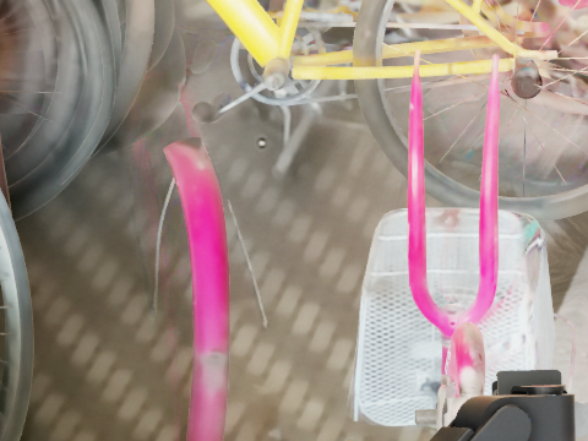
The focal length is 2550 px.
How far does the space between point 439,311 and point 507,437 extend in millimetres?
774

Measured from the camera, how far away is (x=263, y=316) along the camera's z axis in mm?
3864

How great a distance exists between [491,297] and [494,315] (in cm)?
9.0

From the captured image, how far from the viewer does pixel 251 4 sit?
13.001 ft

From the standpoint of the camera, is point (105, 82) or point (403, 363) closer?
point (403, 363)

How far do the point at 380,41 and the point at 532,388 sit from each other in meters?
1.548

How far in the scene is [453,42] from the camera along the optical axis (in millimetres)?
4058

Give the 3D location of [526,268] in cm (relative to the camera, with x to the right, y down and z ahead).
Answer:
(30.2, 6.3, 331.6)

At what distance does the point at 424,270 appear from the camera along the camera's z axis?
317.8 centimetres

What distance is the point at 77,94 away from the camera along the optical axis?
4.022m

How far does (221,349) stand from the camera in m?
3.523

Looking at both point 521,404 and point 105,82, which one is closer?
point 521,404

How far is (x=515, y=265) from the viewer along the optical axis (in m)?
3.319

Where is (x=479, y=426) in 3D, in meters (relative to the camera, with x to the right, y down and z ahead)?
(0.177, 0.197, 2.438)

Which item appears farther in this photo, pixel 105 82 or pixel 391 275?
pixel 105 82

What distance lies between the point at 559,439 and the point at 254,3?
162.2 centimetres

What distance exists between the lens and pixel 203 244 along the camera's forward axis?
3.559 meters
